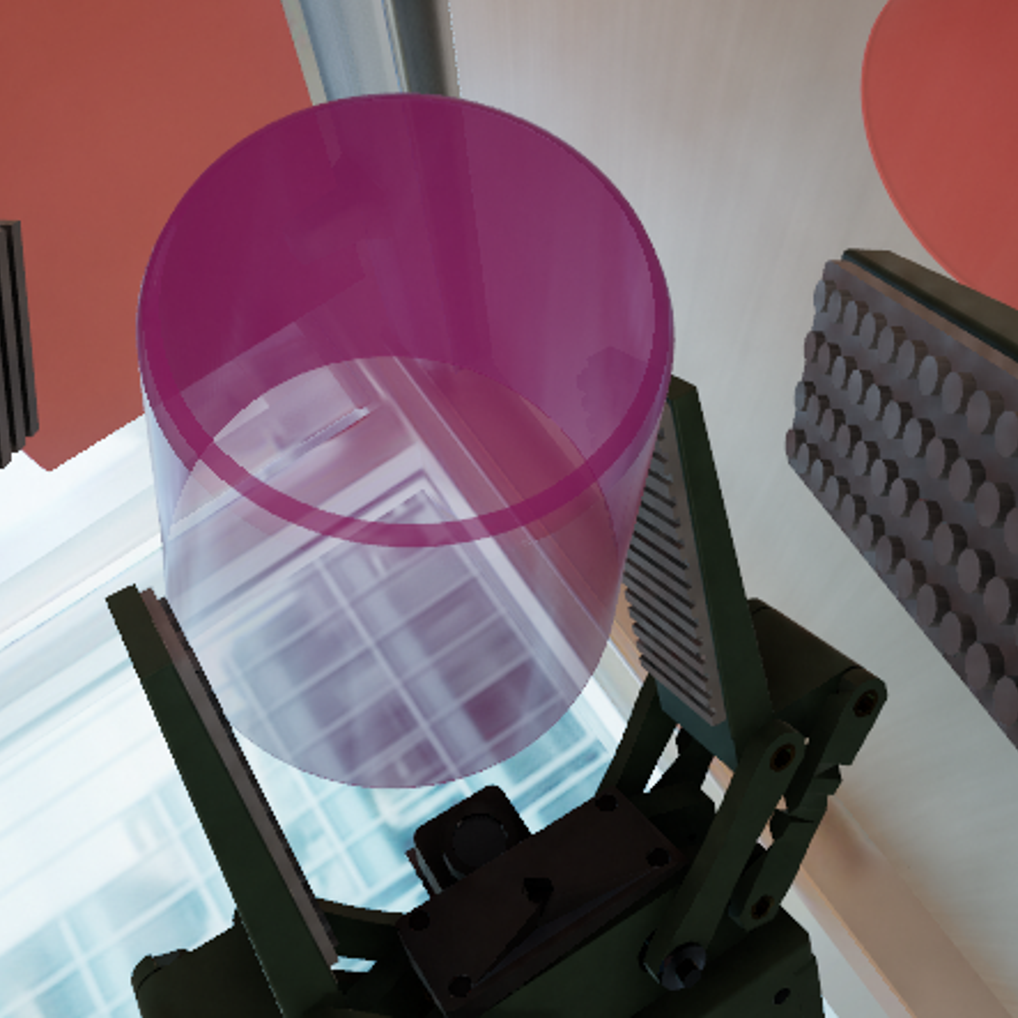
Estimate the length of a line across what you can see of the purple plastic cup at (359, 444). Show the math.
Physical size ≈ 5.3 cm
Endpoints: (151, 469), (663, 409)
Apparent size = √((663 − 151)² + (469 − 409)²) = 516 px
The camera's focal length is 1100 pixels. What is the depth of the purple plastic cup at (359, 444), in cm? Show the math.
Distance from the camera = focal length × physical size ÷ apparent size = 1100 × 5.3 ÷ 516 = 11.3 cm
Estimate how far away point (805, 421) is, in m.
0.111
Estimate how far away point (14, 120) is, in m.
0.610
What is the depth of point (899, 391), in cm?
9.1
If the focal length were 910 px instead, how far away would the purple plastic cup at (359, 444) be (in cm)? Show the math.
Distance from the camera = focal length × physical size ÷ apparent size = 910 × 5.3 ÷ 516 = 9.3 cm
